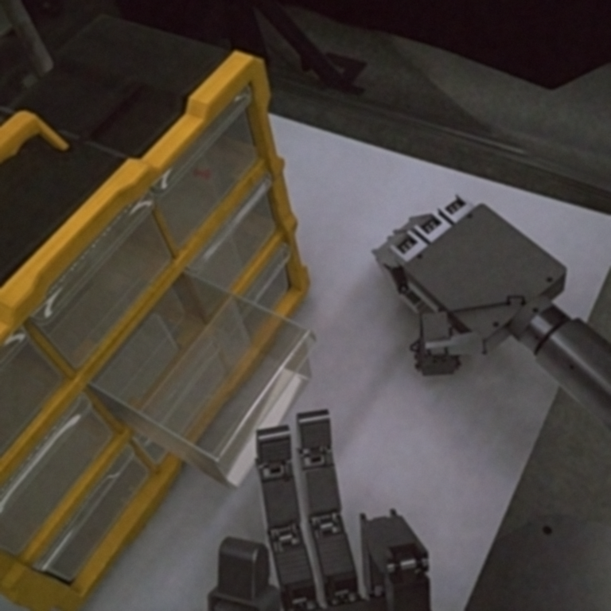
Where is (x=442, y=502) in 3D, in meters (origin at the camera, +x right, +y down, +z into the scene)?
(0.123, 0.177, 0.597)

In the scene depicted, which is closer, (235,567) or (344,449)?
(235,567)

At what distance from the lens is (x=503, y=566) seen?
2.861 ft

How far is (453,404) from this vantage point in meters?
0.649

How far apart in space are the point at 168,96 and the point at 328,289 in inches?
12.74

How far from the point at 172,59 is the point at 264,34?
78.52 inches

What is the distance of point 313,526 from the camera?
47.7 centimetres

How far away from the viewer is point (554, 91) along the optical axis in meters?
1.981

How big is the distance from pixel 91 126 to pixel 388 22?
1.968m

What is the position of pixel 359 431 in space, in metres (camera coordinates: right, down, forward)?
(0.052, 0.122, 0.646)

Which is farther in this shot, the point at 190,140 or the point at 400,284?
the point at 400,284

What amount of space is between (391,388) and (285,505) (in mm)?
229

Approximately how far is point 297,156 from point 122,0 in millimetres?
1584

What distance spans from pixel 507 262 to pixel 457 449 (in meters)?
0.183

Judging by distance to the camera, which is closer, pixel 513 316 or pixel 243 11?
pixel 513 316

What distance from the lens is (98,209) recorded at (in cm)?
41.7

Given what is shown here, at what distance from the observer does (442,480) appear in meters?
0.609

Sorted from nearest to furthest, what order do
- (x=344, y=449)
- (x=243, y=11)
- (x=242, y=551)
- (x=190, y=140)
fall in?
(x=242, y=551), (x=190, y=140), (x=344, y=449), (x=243, y=11)

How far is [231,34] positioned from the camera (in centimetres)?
192.5

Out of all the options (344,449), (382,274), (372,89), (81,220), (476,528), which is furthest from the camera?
(372,89)

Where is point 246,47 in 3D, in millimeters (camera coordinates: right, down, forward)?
(-172, -748, 1928)

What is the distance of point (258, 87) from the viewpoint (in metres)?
0.504

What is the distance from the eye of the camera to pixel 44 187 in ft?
1.431
